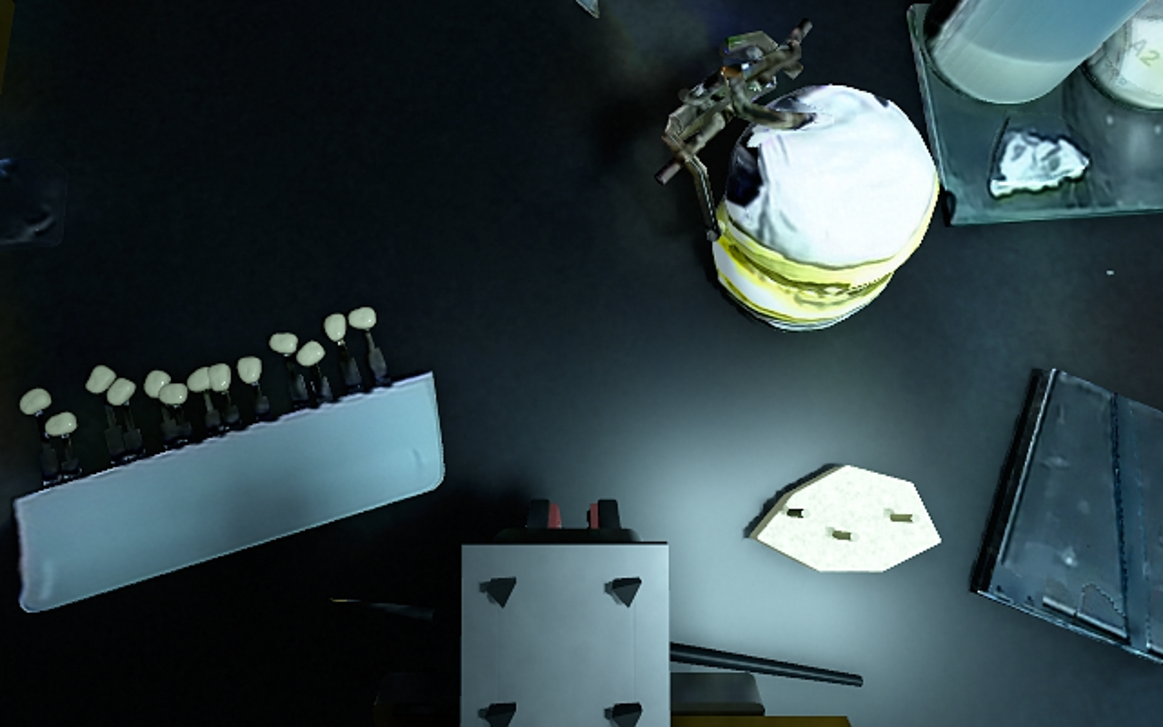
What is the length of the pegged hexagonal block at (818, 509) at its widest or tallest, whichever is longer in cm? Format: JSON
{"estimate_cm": 5.2}
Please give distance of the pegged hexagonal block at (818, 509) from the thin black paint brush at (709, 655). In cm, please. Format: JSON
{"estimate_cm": 6.2}
